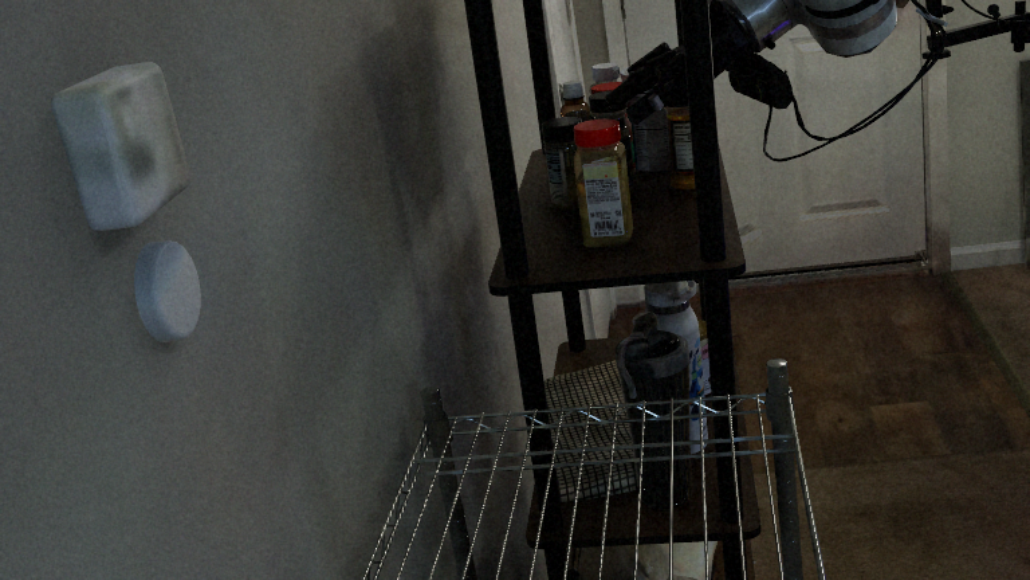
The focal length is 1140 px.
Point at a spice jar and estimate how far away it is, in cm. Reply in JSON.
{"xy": [604, 214], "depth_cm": 137.2}
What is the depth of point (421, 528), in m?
1.333
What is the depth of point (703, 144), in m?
1.247
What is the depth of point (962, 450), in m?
2.822
